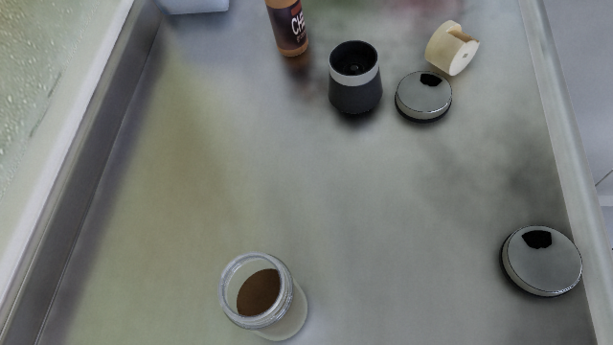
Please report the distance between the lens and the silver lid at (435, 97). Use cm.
40.0 centimetres
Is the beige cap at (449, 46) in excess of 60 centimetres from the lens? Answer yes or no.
No
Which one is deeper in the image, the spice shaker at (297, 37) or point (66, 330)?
The spice shaker at (297, 37)
